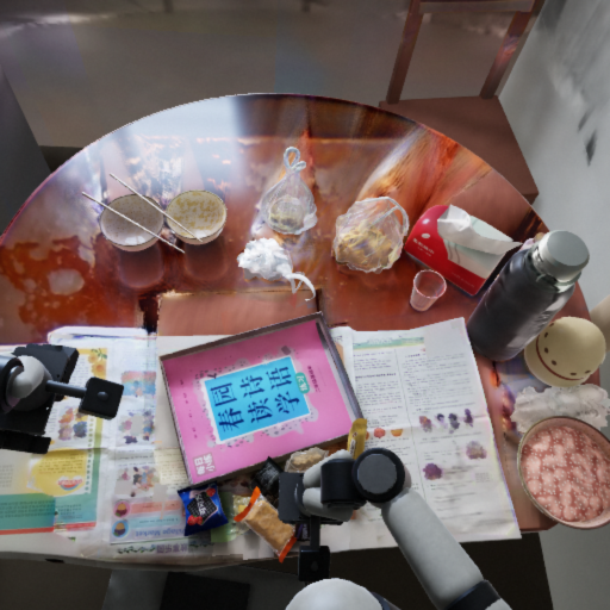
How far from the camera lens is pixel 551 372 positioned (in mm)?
1017

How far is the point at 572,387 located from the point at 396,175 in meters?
0.576

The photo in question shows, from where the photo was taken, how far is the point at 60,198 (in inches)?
46.18

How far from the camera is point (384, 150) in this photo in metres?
1.307

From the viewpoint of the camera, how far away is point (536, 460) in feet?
3.103

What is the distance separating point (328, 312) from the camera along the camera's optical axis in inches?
43.21

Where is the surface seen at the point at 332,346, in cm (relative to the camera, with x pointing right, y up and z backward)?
(5.1, -7.4, -102.8)

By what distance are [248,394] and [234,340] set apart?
0.338 feet

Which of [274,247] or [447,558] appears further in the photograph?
[274,247]

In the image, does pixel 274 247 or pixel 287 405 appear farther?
pixel 274 247

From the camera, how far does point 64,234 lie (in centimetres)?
113.3

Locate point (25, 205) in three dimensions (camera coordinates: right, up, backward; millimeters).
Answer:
(-570, 203, -1158)

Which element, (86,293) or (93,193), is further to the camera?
(93,193)

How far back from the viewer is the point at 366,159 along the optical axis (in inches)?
50.81

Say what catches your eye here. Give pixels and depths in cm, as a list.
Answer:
- red tissue pack (470, 260): 106.7 cm
- cardboard box lid (257, 331): 102.9 cm
- clear plastic bag (292, 211): 111.8 cm
- large bowl (573, 496): 92.2 cm
- beige container (562, 348): 97.8 cm
- black thermos flask (491, 335): 101.2 cm

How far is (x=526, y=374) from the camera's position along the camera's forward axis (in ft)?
3.509

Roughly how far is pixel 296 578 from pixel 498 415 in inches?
27.39

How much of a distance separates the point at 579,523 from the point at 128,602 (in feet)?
3.292
